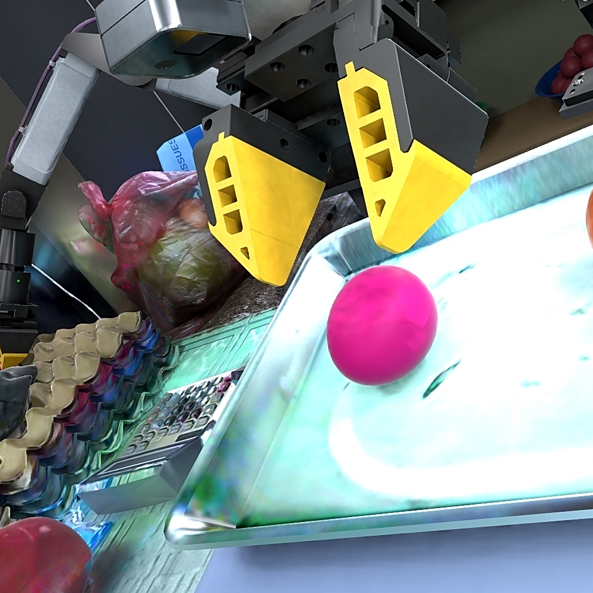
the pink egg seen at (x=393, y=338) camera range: 28 cm
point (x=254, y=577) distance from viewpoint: 28 cm
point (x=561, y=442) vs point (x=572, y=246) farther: point (x=572, y=246)
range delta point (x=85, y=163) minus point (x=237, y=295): 36 cm
